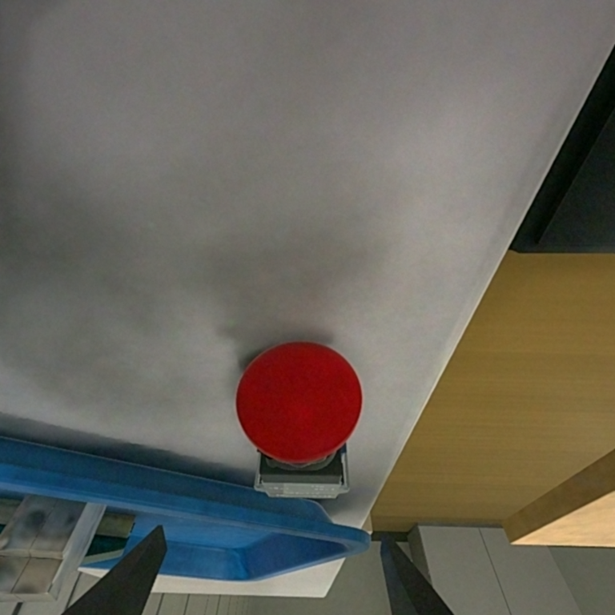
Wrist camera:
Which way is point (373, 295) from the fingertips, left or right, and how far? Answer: Right by 3.1 cm
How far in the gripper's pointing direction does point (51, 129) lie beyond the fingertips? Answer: Roughly 0.6 cm
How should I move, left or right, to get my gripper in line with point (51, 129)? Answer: Left
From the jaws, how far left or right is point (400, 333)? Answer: Right by 4.4 cm
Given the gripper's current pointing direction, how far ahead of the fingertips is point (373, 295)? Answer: Roughly 2.2 cm
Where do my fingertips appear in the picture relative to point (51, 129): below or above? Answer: Below
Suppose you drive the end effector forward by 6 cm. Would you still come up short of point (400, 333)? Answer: No
